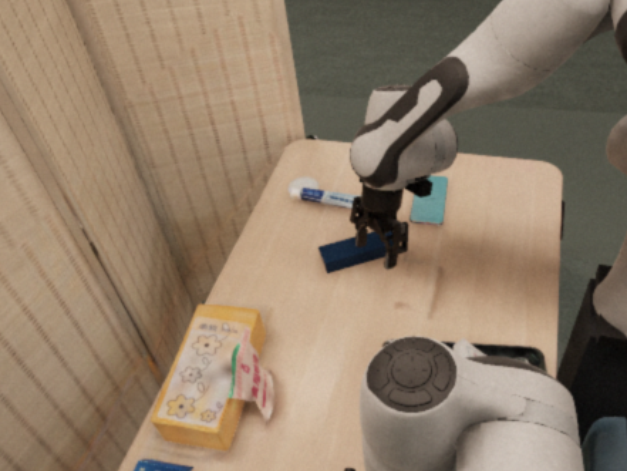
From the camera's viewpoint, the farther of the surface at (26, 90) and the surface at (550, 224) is the surface at (550, 224).
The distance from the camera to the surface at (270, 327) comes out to 4.0 ft.
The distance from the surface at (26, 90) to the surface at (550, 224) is 3.6 ft.
